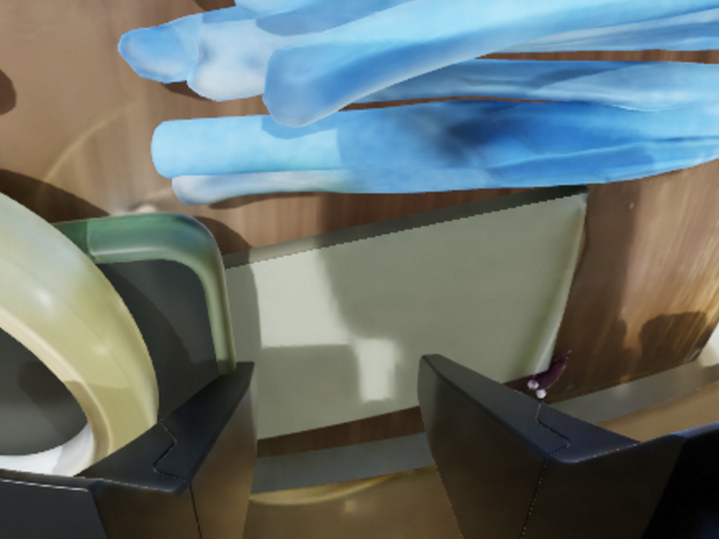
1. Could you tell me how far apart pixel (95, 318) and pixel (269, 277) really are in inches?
1.5
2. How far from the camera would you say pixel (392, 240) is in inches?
3.8
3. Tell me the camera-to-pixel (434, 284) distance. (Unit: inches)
4.2
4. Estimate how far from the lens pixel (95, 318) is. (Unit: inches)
2.6
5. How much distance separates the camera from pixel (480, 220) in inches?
3.9
